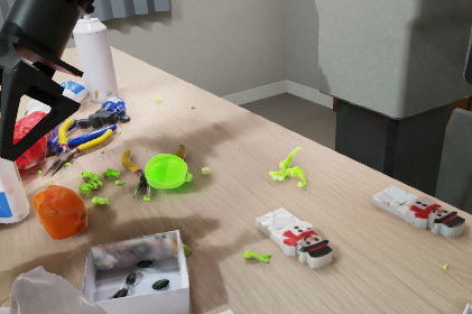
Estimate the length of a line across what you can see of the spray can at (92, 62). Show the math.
Physical size ≈ 5.2 cm
Edge pixels: (80, 65), (112, 59)
Size in the image = √((112 - 80)² + (65 - 59)²) = 33 px
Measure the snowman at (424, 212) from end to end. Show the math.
Physical size ≈ 8.2 cm
Edge pixels: (371, 196), (463, 225)
Size in the image = √((463 - 371)² + (225 - 196)²) = 96 px
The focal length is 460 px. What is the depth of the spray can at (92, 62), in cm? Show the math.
Distance from the camera = focal length · physical size / size in the image = 460 · 5.2 / 33 = 72.5 cm
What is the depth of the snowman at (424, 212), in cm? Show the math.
Distance from the camera = focal length · physical size / size in the image = 460 · 8.2 / 96 = 39.3 cm
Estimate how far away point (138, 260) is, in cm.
37.3
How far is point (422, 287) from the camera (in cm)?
33.1
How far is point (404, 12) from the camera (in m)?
0.53
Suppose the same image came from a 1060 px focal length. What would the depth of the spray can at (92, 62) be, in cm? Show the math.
Distance from the camera = focal length · physical size / size in the image = 1060 · 5.2 / 33 = 167.0 cm
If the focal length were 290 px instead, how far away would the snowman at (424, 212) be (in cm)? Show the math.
Distance from the camera = focal length · physical size / size in the image = 290 · 8.2 / 96 = 24.8 cm
